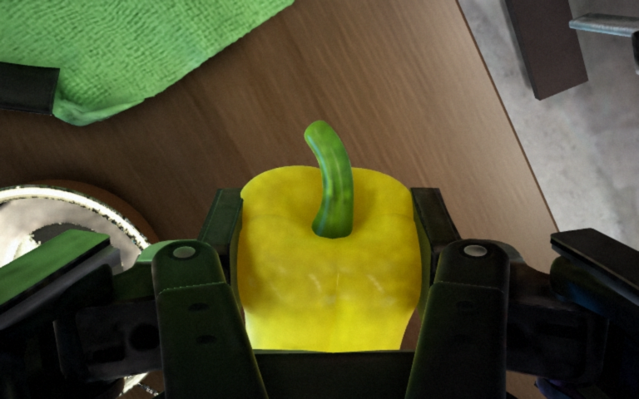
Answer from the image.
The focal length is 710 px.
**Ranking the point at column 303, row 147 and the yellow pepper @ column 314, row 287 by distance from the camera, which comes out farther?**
point at column 303, row 147

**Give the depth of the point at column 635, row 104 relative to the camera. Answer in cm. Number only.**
101.2

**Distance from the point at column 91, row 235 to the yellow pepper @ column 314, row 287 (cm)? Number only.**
4.5

